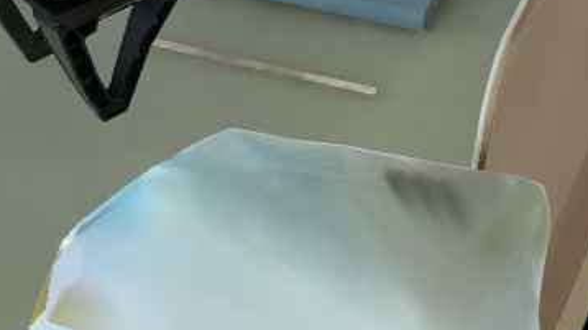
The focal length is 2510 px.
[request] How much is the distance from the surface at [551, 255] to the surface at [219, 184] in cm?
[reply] Close to 27.9 cm.
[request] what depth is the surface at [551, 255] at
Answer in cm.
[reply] 101.0 cm or so.
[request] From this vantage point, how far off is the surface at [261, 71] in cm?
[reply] Approximately 133.1 cm.
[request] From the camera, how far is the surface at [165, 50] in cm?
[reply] I'd say 134.2 cm.
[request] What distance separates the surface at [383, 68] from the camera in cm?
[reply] Roughly 134.0 cm from the viewpoint.
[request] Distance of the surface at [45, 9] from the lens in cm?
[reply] Around 100.1 cm.
